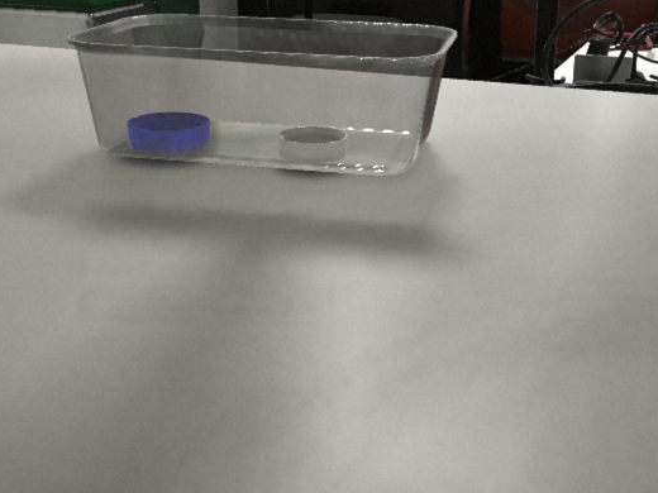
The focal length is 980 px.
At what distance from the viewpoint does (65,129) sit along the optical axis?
50.4 cm

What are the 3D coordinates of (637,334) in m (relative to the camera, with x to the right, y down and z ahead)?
(0.090, 0.026, 0.285)

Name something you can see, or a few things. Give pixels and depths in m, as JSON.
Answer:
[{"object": "clear plastic container", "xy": [391, 80], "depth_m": 0.405}]

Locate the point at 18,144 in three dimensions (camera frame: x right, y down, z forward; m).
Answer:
(-0.150, -0.049, 0.475)

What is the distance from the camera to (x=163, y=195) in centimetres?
40.3

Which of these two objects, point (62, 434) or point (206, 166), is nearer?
point (62, 434)

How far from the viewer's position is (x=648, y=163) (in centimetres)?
45.7

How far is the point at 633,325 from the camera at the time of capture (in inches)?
11.45

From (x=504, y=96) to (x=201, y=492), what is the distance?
43.1 cm

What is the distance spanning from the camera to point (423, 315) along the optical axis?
29.6 cm

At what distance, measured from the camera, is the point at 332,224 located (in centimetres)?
37.2

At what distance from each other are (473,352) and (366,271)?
6.5cm

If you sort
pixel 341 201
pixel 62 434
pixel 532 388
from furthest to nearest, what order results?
pixel 341 201
pixel 532 388
pixel 62 434

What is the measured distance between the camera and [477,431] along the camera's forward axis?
0.23 m

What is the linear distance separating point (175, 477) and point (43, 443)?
0.04m

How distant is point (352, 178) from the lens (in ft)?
1.41

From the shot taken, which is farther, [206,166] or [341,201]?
[206,166]

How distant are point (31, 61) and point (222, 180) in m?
0.32
